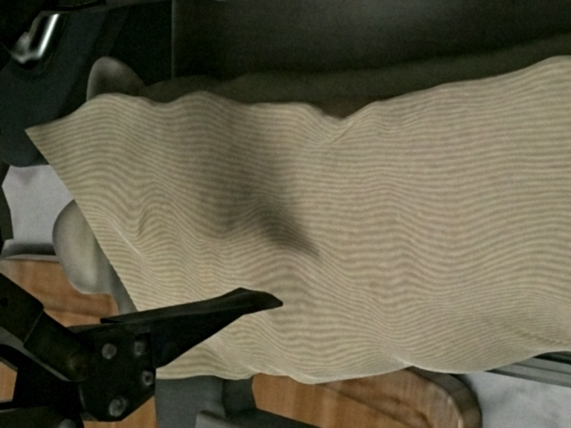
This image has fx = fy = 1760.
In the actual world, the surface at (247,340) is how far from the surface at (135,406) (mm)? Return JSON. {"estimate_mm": 105}
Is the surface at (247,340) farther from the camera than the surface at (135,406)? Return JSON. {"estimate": true}
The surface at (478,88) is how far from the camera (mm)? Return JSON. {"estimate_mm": 498}
